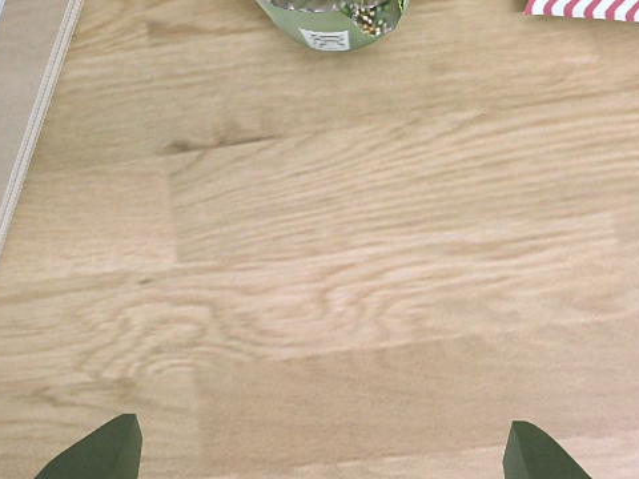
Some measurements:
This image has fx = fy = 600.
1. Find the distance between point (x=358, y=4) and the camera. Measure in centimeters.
Roughly 19.2 cm.
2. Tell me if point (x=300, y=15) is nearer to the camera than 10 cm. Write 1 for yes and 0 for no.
0
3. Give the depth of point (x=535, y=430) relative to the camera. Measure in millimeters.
Roughly 127 mm.
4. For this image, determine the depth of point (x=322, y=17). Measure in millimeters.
Roughly 213 mm.
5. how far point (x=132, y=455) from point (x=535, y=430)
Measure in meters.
Roughly 0.086 m.
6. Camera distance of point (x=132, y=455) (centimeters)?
Roughly 12.9 cm.
